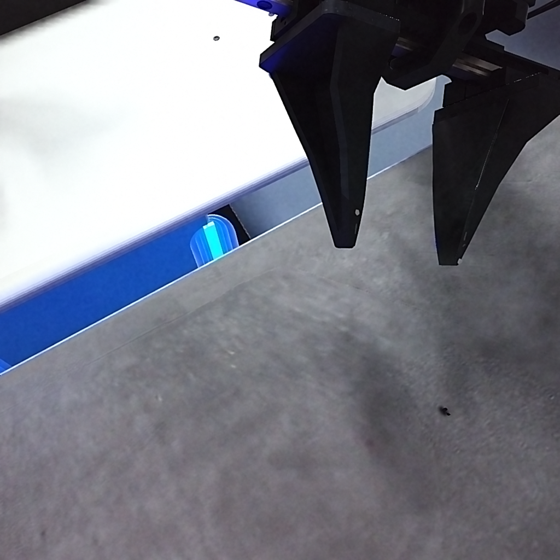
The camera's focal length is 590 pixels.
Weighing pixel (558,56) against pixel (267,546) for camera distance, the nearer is pixel (267,546).
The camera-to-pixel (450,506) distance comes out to 282 millimeters.
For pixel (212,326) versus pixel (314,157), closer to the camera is pixel (314,157).
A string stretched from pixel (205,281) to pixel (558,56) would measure 1428 millimeters.
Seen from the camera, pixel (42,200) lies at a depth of 408 millimeters.
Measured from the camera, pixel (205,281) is 362 millimeters away.
